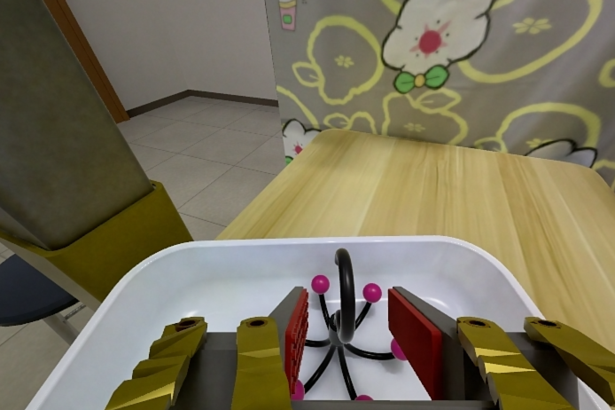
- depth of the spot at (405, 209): 401 mm
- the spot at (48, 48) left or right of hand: left
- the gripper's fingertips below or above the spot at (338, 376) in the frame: above
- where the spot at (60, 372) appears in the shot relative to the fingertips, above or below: below
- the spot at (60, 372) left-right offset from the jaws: left 187 mm
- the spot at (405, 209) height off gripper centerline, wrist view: up 75 mm
